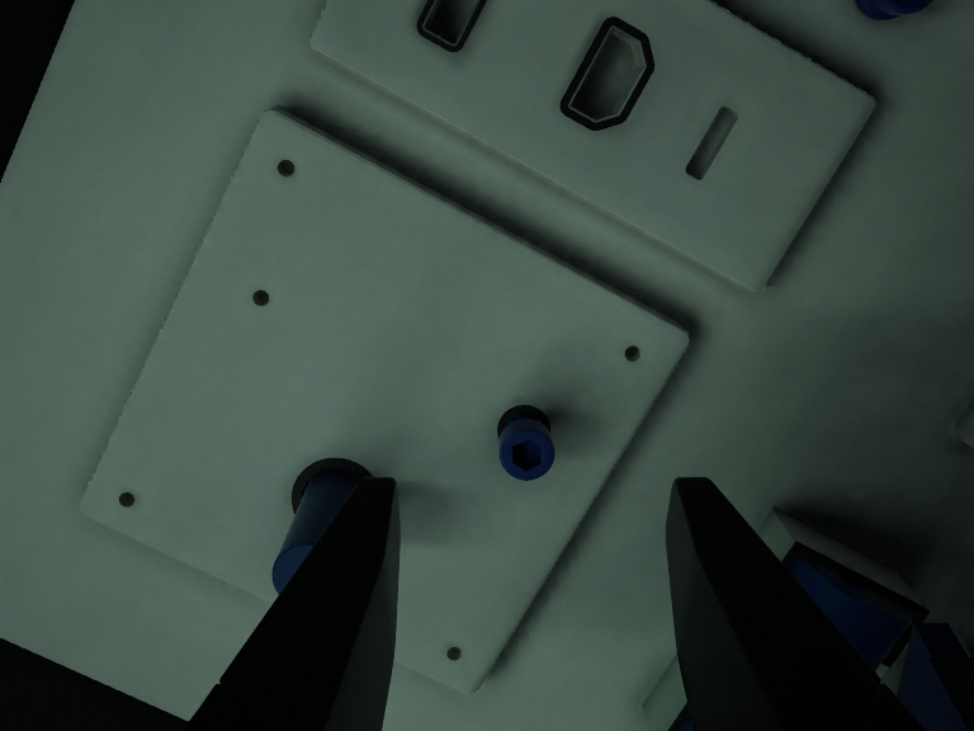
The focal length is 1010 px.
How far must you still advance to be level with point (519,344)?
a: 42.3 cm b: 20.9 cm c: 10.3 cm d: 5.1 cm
c

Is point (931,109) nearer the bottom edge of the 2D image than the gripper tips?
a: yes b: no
b

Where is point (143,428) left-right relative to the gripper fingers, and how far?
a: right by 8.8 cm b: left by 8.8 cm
b

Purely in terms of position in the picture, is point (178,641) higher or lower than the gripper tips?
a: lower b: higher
a

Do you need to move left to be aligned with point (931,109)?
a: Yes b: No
b

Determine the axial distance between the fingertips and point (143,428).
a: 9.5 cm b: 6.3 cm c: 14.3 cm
a

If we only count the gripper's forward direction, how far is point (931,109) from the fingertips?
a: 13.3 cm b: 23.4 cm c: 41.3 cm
a

